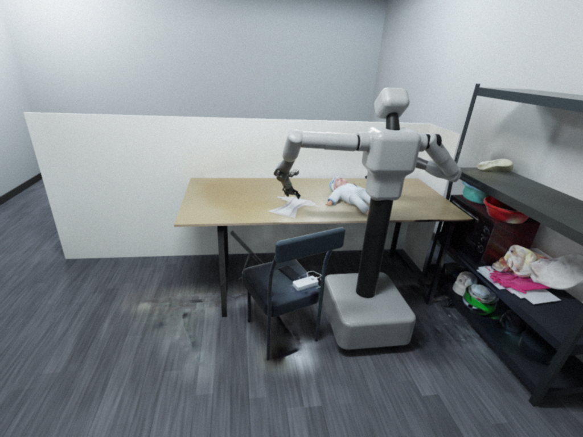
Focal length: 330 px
What's the camera depth reading for the point at [565, 390]? I need it in centimetres. 179
Find the depth of the point at [192, 151]. I need it in centimetres. 261
How much is the distance from the point at [330, 148] to the white paper sheets at pixel [549, 297]? I need it in centimetres. 157
